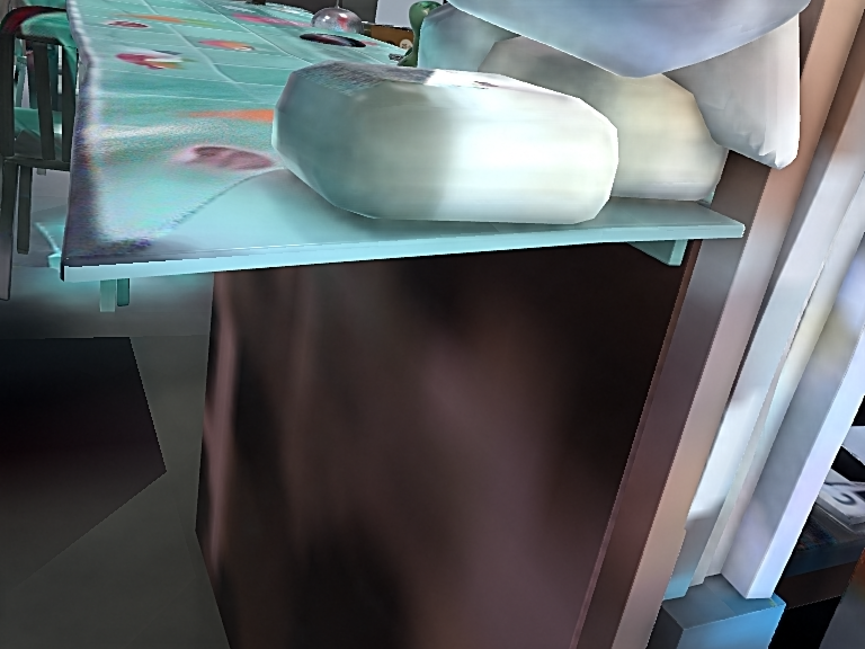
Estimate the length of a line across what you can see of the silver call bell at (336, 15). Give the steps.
True span: about 5.2 cm
Edge pixels: (316, 12), (360, 19)
Span in the image = sqrt((360 - 316)^2 + (19 - 12)^2) = 45 px
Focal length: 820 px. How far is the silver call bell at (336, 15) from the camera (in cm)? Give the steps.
Distance from the camera = focal length * true span / span in the image = 820 * 5.2 / 45 = 94.8 cm
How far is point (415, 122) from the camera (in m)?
0.294
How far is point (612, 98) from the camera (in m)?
0.387
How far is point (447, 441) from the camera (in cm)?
71.5
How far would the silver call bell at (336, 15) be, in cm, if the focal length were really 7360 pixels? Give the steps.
Distance from the camera = focal length * true span / span in the image = 7360 * 5.2 / 45 = 850.5 cm
